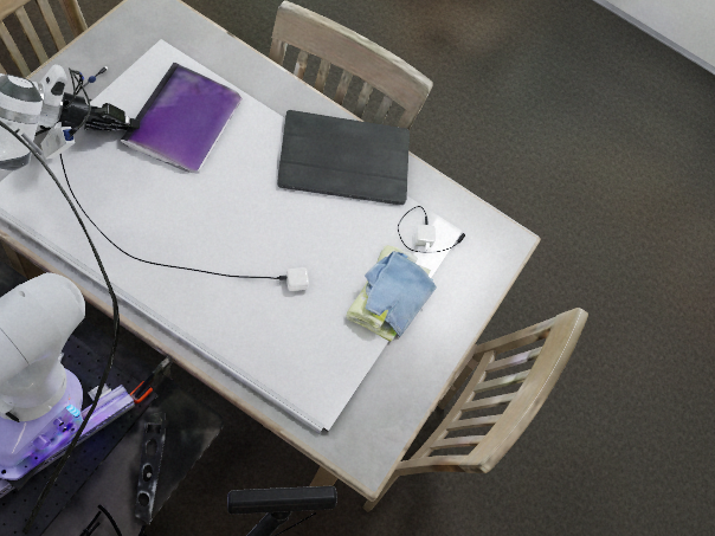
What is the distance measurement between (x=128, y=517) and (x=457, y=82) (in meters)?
2.116

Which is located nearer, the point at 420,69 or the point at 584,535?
the point at 584,535

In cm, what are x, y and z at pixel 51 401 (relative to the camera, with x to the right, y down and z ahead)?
(-53.4, 23.4, 149.1)

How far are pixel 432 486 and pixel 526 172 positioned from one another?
1.220 metres

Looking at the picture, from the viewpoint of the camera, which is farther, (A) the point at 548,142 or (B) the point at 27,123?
(A) the point at 548,142

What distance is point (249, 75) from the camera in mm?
2071

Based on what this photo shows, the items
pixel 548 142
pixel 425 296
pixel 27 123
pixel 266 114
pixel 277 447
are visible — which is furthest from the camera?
pixel 548 142

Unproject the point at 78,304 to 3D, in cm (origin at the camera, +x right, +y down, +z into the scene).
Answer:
(-43.7, 5.7, 133.1)

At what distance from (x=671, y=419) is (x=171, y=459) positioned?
68.38 inches

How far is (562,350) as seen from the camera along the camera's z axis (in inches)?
67.81

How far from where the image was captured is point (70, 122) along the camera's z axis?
1.815 metres

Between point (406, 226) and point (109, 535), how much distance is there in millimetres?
905

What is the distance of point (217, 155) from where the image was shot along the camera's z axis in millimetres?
1949

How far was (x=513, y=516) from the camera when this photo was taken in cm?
246.1

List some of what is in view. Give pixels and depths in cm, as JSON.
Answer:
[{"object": "blue cloth", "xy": [413, 290], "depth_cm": 184.0}, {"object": "chair", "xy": [558, 329], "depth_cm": 180.6}, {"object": "purple notebook", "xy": [197, 117], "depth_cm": 196.6}]

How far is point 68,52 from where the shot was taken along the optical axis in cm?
201.2

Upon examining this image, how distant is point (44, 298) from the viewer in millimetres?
1298

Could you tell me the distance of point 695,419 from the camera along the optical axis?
2692 millimetres
